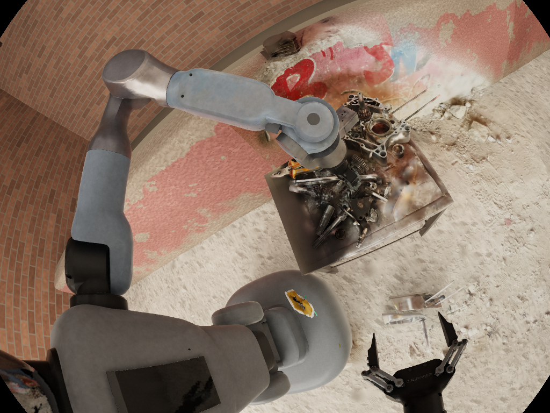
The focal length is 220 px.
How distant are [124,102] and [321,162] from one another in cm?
39.2

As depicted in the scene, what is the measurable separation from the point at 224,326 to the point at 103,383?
0.910 ft

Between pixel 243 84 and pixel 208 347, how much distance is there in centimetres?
39.8

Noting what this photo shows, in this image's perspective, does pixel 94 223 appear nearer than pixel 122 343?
No

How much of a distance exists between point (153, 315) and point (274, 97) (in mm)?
377

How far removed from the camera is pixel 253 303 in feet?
1.75

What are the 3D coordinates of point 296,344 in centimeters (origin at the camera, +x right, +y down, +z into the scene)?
(7.5, 48.9, 68.0)

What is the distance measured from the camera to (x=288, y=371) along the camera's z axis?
715mm

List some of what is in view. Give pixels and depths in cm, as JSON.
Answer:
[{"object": "dark finned cylinder", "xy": [279, 44], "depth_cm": 58.5}, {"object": "silver crankcase", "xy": [360, 136], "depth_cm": 66.2}, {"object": "dark oil pump plate", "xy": [357, 204], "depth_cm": 59.6}, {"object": "long steel bar", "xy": [309, 181], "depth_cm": 70.0}, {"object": "boxy metal assembly", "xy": [400, 303], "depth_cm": 72.6}, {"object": "orange handled pliers", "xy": [292, 165], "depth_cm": 74.6}]

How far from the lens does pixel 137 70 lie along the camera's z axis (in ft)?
0.88

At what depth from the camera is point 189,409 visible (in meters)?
0.18

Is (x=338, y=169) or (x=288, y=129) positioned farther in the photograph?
(x=338, y=169)

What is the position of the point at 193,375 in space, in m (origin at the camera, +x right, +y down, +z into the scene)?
(-0.108, 0.224, 0.221)

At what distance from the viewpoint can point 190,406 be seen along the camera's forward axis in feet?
0.61

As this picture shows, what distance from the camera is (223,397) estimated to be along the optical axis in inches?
9.18

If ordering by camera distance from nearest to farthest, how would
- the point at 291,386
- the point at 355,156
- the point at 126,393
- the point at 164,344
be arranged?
1. the point at 126,393
2. the point at 164,344
3. the point at 355,156
4. the point at 291,386

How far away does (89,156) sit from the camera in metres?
0.26

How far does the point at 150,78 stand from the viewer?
287mm
